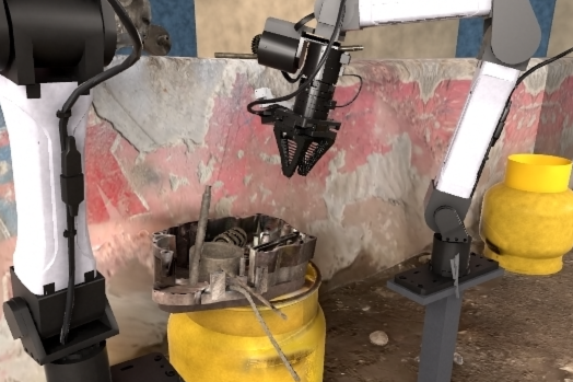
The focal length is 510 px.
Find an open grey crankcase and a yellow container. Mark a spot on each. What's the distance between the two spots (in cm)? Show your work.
Open grey crankcase: pixel (234, 284), depth ≈ 73.4 cm
Yellow container: pixel (531, 238), depth ≈ 143.4 cm
Difference across the image ≈ 75.4 cm
Depth difference = 143.4 − 73.4 = 70.0 cm
Total distance = √(difference across the image² + depth difference²) = √(75.4² + 70.0²) = 102.9 cm
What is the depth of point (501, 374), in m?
1.026
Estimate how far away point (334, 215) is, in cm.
128.7
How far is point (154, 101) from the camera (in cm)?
90.2
